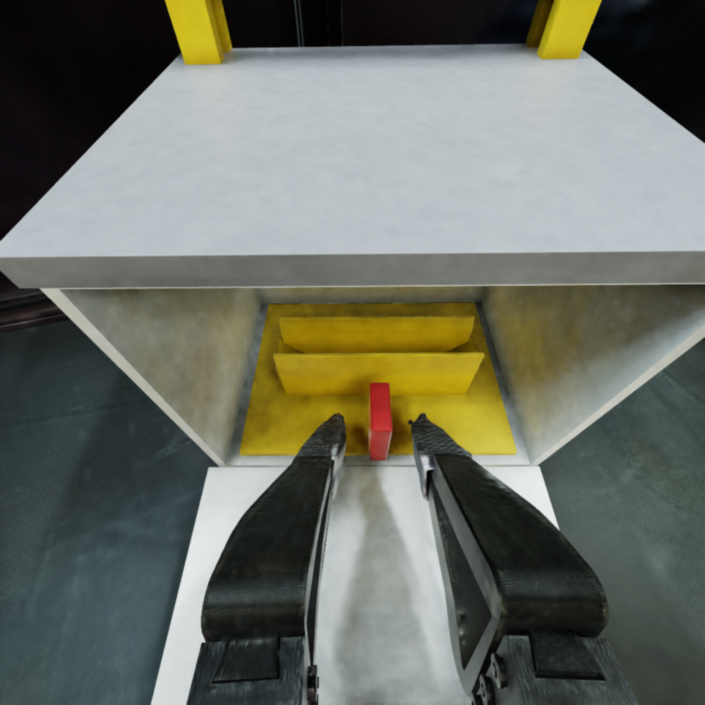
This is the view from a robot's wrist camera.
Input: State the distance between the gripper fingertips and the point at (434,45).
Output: Around 15.0 centimetres.
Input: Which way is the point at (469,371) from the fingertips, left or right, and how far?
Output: 4.2 centimetres right.
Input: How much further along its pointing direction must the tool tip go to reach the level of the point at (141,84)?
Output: Around 13.1 centimetres.
